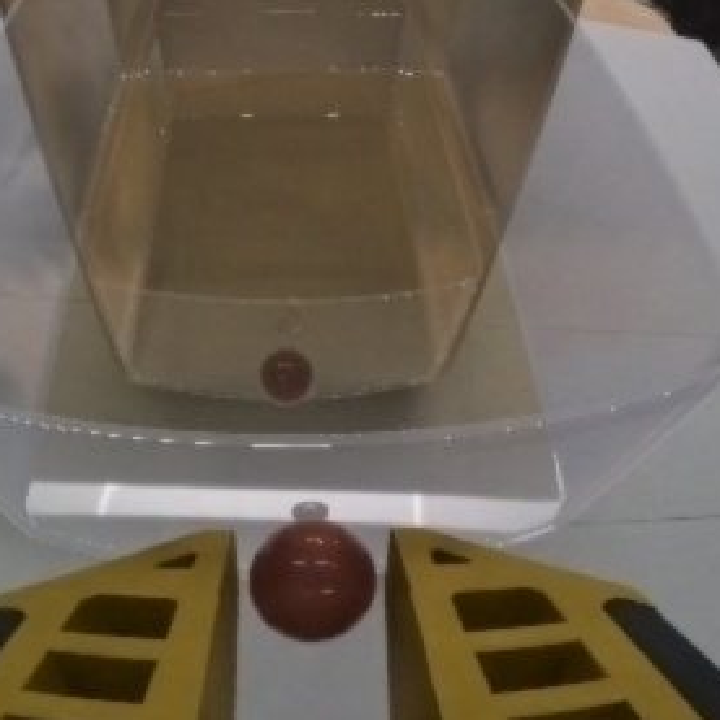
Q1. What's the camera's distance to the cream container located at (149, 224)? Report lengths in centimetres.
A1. Maybe 16.8 centimetres.

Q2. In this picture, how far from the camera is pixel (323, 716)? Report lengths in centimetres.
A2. Roughly 20.2 centimetres.

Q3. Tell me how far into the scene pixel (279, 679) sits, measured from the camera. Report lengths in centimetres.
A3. The camera is 20.7 centimetres from pixel (279, 679).

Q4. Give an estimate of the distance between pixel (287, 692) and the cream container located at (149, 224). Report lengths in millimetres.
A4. About 152 millimetres apart.

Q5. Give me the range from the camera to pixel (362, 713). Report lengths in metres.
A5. Maybe 0.204 metres.

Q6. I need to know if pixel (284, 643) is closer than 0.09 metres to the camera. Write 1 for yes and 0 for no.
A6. 0

